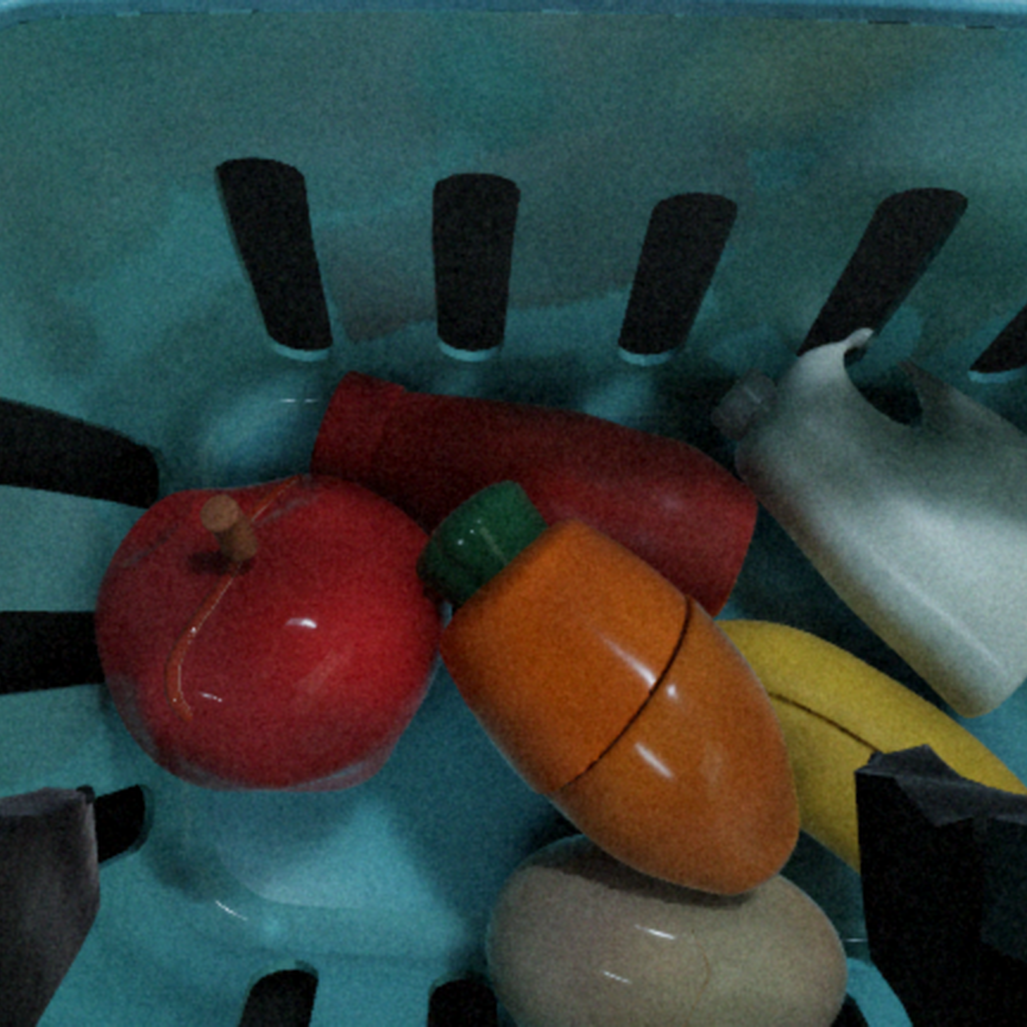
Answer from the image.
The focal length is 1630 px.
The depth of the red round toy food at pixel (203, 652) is 25.3 centimeters.
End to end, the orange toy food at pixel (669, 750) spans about 7.7 centimeters.
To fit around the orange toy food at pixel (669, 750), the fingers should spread 4.0 centimeters.
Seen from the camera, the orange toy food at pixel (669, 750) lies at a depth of 24.9 centimeters.
